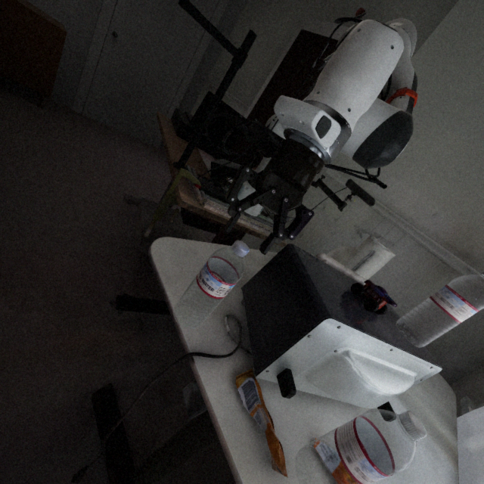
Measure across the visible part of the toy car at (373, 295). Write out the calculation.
Physical span ≈ 5.0 cm
Endpoints: (363, 304), (383, 288)
Span in pixels = sqrt((383 - 363)^2 + (304 - 288)^2) = 26 px
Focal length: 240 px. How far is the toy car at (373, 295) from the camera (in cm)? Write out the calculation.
Depth = focal length * physical span / span in pixels = 240 * 5.0 / 26 = 46.2 cm
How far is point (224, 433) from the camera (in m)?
0.340
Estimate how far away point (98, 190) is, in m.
1.891
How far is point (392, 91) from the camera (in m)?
0.463
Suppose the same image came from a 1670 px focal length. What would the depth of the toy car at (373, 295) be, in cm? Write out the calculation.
Depth = focal length * physical span / span in pixels = 1670 * 5.0 / 26 = 321.2 cm
